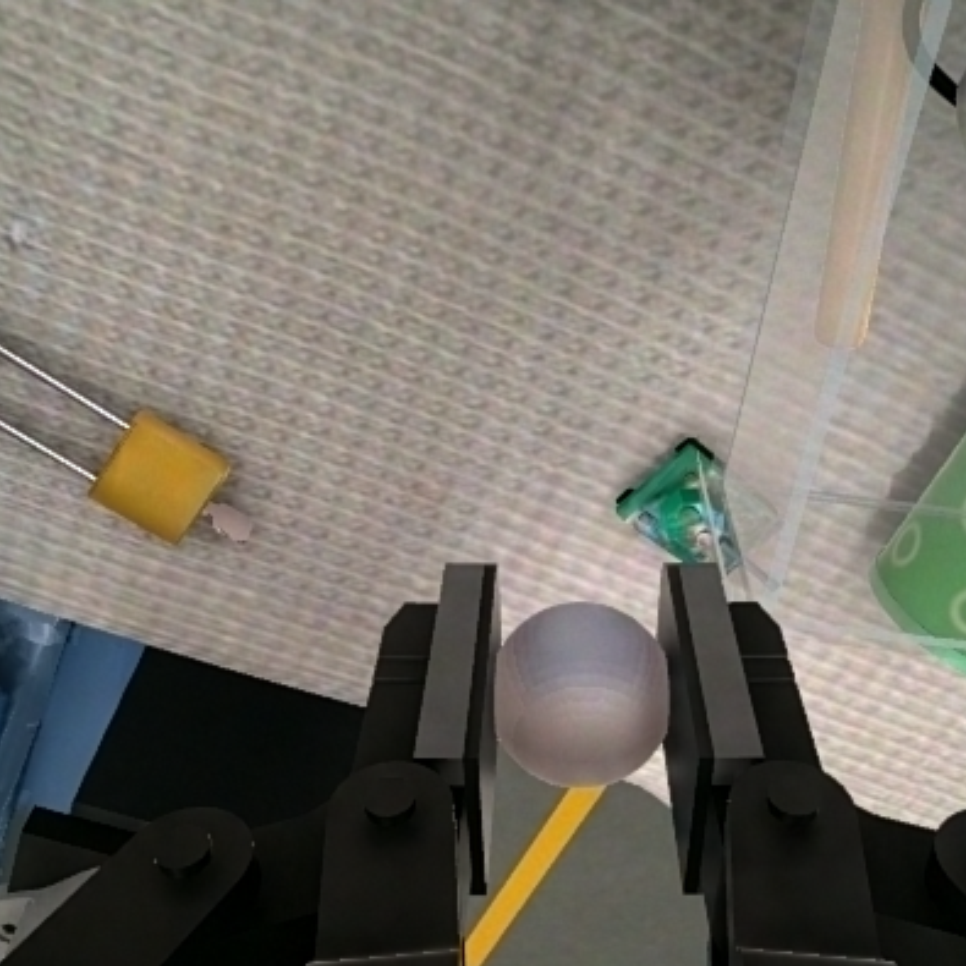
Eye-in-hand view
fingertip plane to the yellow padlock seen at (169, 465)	8.2 in
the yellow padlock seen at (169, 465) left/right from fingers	Left: 5.2 in
